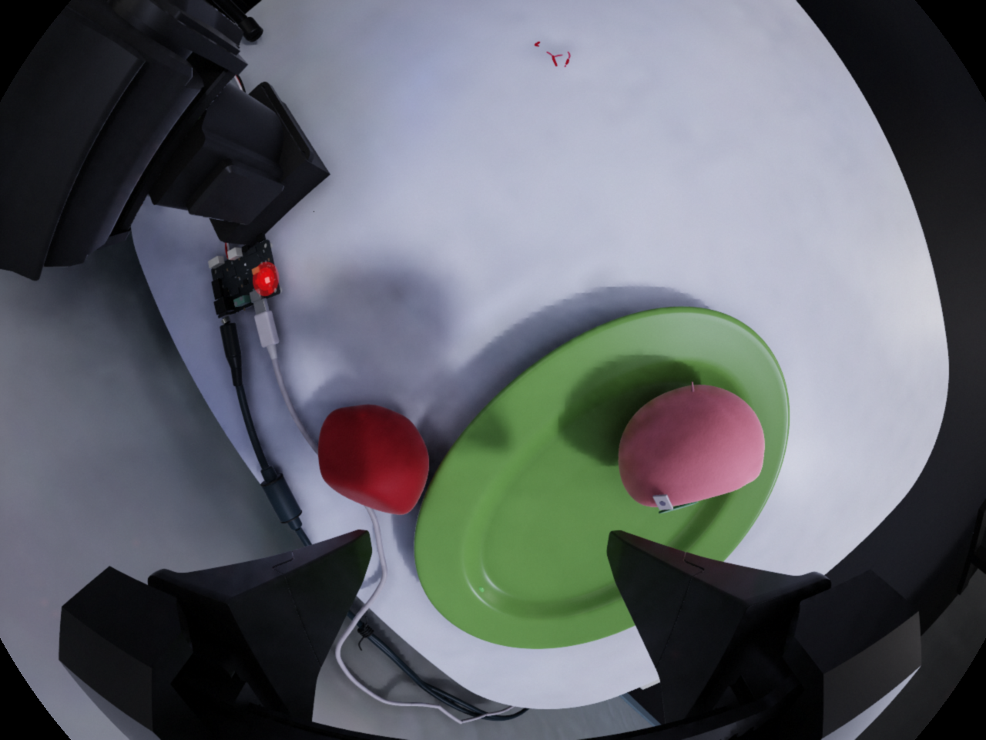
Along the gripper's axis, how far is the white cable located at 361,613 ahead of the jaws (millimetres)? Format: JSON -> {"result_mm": 59}
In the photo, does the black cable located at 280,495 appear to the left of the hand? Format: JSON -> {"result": true}
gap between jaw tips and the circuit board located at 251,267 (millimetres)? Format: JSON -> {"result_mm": 180}
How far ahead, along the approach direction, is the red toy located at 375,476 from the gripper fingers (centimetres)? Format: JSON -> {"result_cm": 2.3}
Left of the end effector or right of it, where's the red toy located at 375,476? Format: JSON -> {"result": "left"}
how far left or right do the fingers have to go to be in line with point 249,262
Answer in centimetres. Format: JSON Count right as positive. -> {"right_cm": -13.0}
